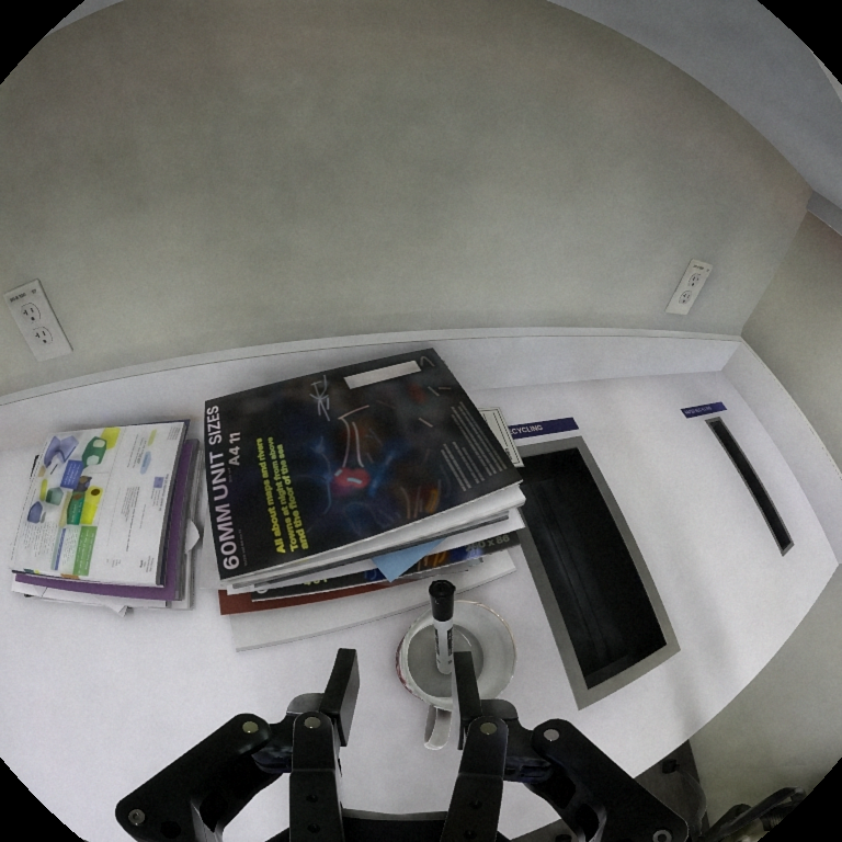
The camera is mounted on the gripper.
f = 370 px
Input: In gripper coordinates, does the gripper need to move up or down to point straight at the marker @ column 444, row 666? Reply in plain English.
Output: In the tool frame, the vertical direction toward the marker @ column 444, row 666 is down.
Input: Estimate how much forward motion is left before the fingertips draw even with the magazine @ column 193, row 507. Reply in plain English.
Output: The gripper's remaining advance to be level with the magazine @ column 193, row 507 is 0.244m.
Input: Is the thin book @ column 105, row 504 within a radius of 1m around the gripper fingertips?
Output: yes
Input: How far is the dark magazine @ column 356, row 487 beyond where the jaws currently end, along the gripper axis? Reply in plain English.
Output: The along-axis distance from the fingertips to the dark magazine @ column 356, row 487 works out to 0.187m.
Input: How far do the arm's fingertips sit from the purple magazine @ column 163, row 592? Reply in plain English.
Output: The gap from the gripper tips to the purple magazine @ column 163, row 592 is around 0.315m.
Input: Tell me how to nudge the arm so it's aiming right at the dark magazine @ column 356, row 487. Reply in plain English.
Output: The horizontal and vertical correction to target the dark magazine @ column 356, row 487 is 0.049m to the left and 0.029m up.
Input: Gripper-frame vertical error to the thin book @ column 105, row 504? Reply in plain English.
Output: The TCP, moving up or down in gripper coordinates to center on the thin book @ column 105, row 504, needs to go 0.013m down.
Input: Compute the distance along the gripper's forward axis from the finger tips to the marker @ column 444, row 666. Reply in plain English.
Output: The gripper's remaining advance to be level with the marker @ column 444, row 666 is 0.149m.
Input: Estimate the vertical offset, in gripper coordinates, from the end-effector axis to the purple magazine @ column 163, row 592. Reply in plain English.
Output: The up/down move of the end effector in its own frame that lines it up with the purple magazine @ column 163, row 592 is 0.089m down.
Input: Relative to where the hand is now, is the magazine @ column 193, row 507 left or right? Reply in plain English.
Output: The magazine @ column 193, row 507 lies to the gripper's left.
